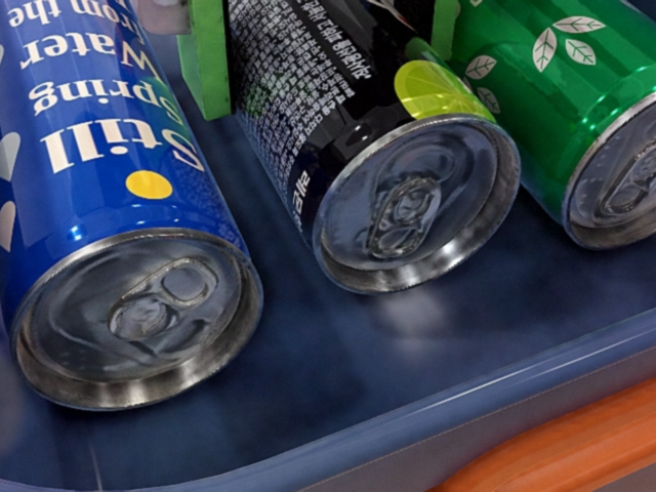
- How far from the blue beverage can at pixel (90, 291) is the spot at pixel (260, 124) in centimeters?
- around 6.2 cm
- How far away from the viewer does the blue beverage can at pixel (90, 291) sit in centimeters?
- around 15.9 cm
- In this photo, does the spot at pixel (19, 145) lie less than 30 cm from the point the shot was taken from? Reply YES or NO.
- YES
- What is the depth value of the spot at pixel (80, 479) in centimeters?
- around 17.4 cm
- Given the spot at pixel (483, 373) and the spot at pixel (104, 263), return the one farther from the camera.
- the spot at pixel (483, 373)
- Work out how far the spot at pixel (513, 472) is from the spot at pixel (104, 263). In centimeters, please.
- around 9.2 cm
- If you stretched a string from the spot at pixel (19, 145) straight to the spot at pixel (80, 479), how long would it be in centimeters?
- around 7.3 cm
